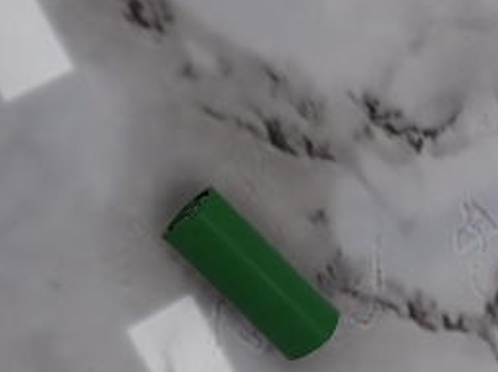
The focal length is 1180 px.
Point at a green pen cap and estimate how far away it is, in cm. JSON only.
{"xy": [215, 257], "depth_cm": 18.9}
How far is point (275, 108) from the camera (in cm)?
20.2
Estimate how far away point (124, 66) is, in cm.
19.2
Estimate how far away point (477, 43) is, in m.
0.22
